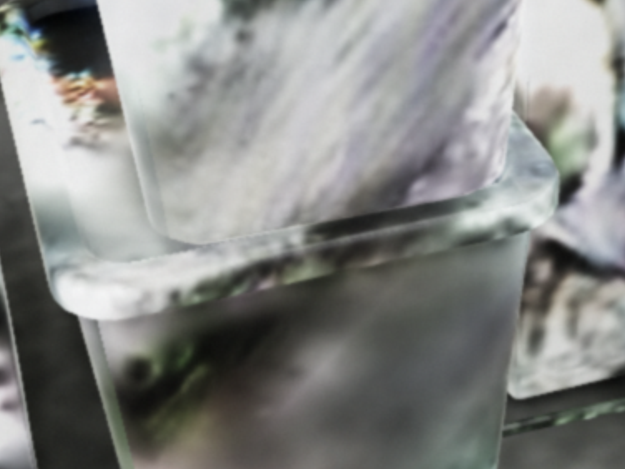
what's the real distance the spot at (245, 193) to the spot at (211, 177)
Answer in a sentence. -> The spot at (245, 193) and the spot at (211, 177) are 0.9 inches apart.
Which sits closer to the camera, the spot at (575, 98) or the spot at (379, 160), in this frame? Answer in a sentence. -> Between the spot at (575, 98) and the spot at (379, 160), the lens is nearest to the spot at (379, 160).
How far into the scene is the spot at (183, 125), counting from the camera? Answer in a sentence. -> The picture puts the spot at (183, 125) at a depth of 31.0 inches.
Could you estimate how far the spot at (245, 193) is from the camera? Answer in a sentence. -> Along the camera's viewing axis, the spot at (245, 193) is 32.5 inches out.
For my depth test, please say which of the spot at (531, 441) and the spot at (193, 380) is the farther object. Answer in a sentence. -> In terms of distance to the camera, between the spot at (531, 441) and the spot at (193, 380) the larger belongs to the spot at (531, 441).
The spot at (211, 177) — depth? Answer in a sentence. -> Looking through the camera, the spot at (211, 177) is about 32.0 inches away.
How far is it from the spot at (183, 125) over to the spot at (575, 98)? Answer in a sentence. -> The real-world distance between the spot at (183, 125) and the spot at (575, 98) is approximately 12.6 inches.
